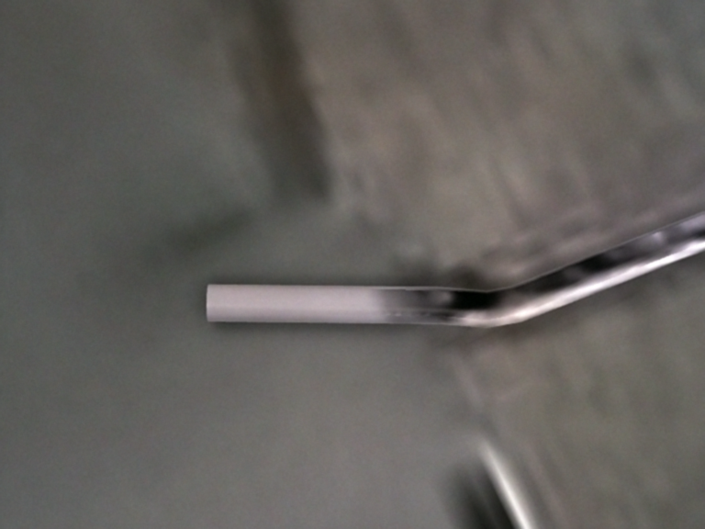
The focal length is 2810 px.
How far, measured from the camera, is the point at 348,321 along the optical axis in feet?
3.212

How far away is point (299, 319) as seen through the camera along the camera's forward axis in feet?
3.207

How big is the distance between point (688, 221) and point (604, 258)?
0.032 meters

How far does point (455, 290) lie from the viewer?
97.7 cm

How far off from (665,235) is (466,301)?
73mm

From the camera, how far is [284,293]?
3.202 feet

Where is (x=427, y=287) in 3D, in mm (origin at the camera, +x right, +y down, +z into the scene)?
(26, 8, 979)

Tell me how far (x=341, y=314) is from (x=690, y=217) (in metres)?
0.127

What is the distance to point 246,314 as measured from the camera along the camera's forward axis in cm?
97.6

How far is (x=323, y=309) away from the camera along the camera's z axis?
97.5cm

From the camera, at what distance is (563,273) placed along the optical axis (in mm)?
975

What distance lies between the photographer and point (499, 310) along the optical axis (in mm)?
973

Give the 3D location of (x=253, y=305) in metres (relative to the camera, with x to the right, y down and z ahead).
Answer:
(-0.034, 0.014, 0.975)

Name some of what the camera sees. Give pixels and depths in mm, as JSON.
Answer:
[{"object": "long thin bar", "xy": [573, 280], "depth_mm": 973}]

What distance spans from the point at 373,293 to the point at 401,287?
0.034 feet
